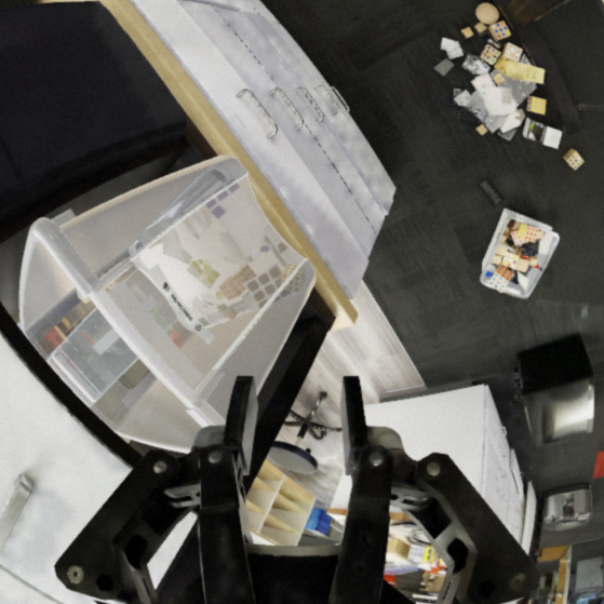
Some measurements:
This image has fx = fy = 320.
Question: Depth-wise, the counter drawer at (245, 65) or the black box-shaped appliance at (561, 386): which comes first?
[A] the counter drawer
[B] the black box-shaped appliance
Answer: A

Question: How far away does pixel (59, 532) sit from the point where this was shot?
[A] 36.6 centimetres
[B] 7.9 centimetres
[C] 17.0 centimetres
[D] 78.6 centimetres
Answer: C

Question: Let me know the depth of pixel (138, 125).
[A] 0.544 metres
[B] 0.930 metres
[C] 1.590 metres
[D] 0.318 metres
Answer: D

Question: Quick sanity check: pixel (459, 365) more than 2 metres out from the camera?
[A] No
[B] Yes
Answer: A

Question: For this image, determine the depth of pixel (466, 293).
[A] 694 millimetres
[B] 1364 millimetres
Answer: B

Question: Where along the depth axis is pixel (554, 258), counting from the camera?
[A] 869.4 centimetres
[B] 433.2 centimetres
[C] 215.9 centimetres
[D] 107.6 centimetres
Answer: D

